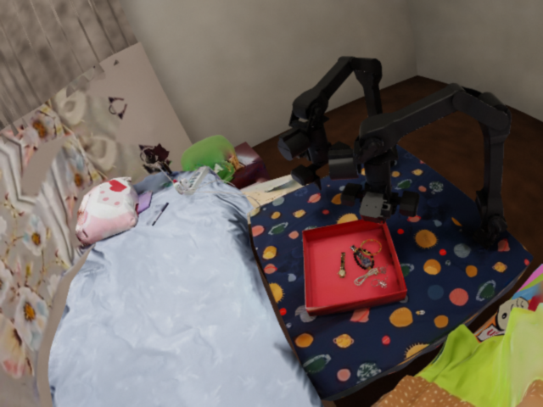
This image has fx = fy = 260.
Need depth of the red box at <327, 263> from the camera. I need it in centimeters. 67.9 centimetres
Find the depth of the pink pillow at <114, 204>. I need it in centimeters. 104.1 centimetres
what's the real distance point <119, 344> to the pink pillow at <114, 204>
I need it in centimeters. 66.9 centimetres
